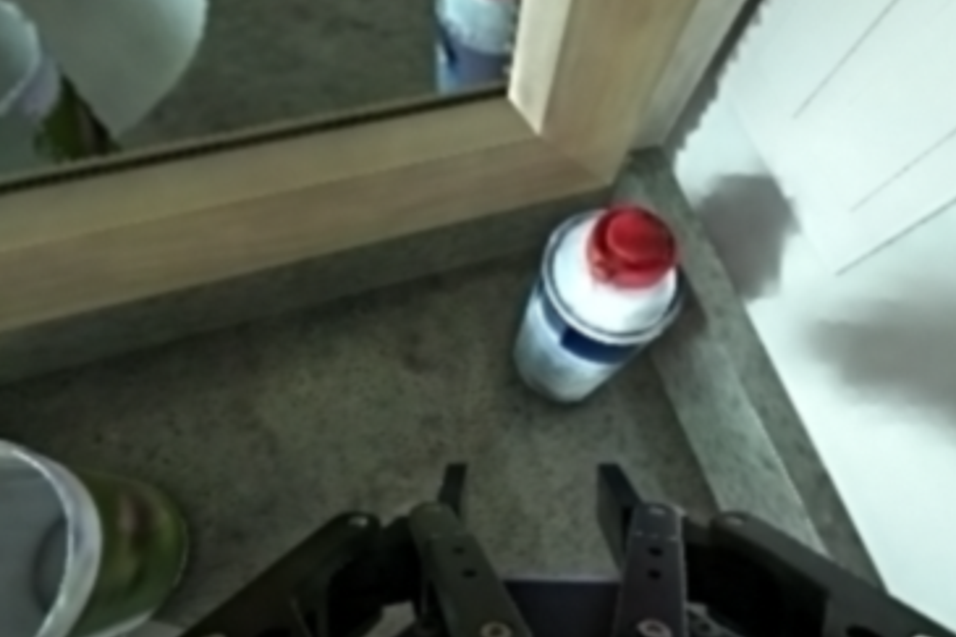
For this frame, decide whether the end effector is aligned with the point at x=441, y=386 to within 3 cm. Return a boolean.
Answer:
False
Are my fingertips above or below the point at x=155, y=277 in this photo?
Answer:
In the photo, the fingertips are below the point at x=155, y=277.
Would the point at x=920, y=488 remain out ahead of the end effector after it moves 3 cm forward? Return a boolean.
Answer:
False
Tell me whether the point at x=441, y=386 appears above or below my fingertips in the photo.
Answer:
The point at x=441, y=386 appears above the fingertips in the photo.
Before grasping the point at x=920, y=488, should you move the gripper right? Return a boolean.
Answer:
True
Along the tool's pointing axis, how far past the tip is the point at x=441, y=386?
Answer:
13.5 cm or so.
